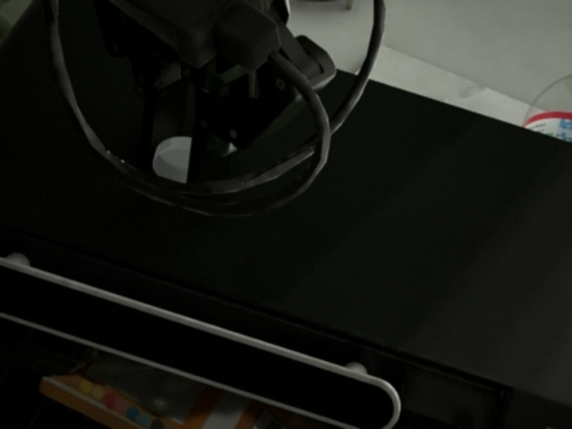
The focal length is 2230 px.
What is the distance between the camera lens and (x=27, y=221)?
0.98 metres

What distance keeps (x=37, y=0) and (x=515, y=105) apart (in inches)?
18.68

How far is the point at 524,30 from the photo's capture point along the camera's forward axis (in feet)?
5.22

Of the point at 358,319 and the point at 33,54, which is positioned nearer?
the point at 358,319

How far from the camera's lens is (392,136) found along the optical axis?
42.56 inches

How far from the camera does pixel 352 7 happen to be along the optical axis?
5.157 feet

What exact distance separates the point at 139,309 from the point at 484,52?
2.205 feet

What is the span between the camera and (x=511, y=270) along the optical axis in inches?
39.88

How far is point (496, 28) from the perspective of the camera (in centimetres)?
158.6

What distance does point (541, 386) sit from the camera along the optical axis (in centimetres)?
95.1

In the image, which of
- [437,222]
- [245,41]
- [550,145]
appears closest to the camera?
[245,41]

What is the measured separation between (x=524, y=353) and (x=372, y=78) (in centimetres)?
54.6

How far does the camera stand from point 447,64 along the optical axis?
1.53 meters

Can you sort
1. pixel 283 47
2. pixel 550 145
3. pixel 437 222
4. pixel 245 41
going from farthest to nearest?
pixel 550 145 → pixel 437 222 → pixel 283 47 → pixel 245 41

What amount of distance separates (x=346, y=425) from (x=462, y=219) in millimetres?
148

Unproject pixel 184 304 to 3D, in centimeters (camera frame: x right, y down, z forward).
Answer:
(-4.4, 3.9, 96.6)

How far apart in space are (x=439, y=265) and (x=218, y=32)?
0.23 metres

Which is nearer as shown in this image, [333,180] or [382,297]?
[382,297]

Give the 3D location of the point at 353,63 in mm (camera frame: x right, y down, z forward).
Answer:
(46, -102, 1513)

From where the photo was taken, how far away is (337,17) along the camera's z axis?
1.56 metres

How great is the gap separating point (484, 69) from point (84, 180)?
58.6 centimetres

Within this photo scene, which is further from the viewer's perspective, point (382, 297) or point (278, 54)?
point (382, 297)

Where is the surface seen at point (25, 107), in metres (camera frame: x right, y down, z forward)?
(-0.122, -0.050, 1.043)
